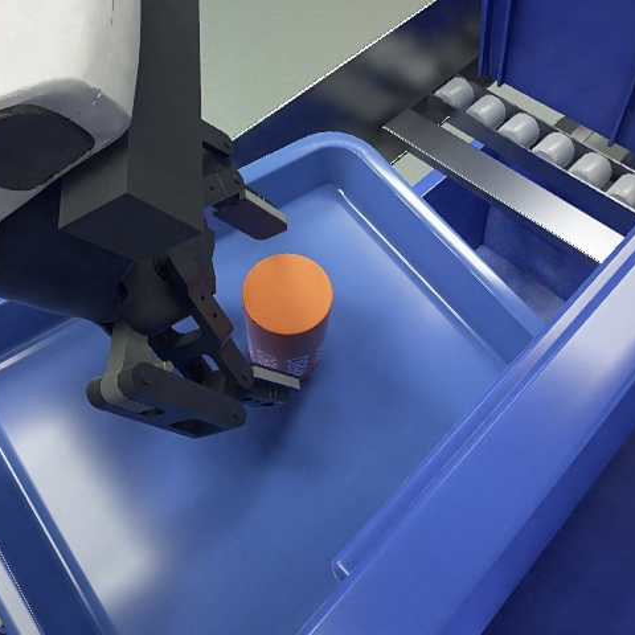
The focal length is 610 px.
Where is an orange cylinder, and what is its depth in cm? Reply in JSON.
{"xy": [271, 310], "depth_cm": 29.1}
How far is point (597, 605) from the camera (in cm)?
30.9
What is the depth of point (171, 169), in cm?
15.9
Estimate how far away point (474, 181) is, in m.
0.47
